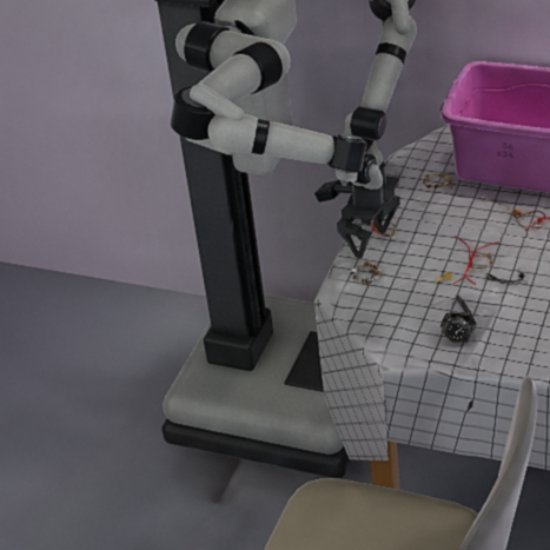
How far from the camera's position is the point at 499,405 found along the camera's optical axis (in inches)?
103.16

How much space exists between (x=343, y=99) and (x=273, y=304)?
1.943 feet

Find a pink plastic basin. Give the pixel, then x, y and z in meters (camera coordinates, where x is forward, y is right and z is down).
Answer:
[544,139], at (2.896, 0.577, -0.290)

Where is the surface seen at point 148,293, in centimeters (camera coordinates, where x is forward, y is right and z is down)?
(401.2, -37.1, 5.5)

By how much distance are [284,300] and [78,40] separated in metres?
0.869

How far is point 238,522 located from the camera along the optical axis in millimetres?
3306

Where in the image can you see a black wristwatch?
[454,324]

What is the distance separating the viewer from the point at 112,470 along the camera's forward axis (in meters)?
3.480

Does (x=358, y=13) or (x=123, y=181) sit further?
(x=123, y=181)

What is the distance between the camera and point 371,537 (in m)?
2.644

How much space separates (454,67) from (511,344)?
0.836 m

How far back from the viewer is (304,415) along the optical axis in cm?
328.1

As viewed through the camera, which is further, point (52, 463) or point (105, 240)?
point (105, 240)

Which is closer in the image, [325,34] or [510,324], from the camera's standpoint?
[510,324]

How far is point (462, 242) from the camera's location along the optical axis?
2902 mm

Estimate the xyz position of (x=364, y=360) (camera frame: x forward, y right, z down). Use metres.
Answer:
(2.684, 0.177, 0.170)

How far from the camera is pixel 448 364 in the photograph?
2.619m

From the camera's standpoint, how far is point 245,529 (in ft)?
10.782

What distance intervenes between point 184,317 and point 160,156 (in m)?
0.496
